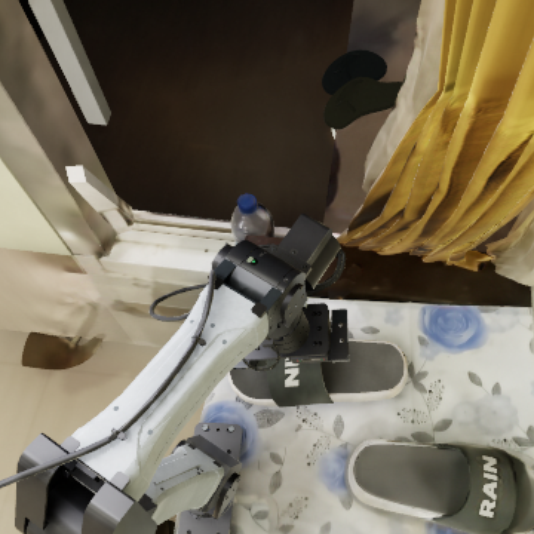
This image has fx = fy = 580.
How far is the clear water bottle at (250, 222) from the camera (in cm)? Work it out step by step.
Actual span ≈ 7.7 cm
Edges: (231, 227), (272, 218)
Apparent span = sqrt((272 - 231)^2 + (227 - 218)^2) = 42 px
Distance = focal length * actual span / apparent span = 580 * 7.7 / 42 = 106.3 cm
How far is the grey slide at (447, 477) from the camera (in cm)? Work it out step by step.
Actual span ≈ 11.3 cm
Edges: (445, 525), (450, 443)
Apparent span = sqrt((450 - 445)^2 + (525 - 443)^2) = 82 px
Distance = focal length * actual span / apparent span = 580 * 11.3 / 82 = 79.9 cm
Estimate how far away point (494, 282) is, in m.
1.03
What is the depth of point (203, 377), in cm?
47.6
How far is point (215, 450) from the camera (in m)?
0.73
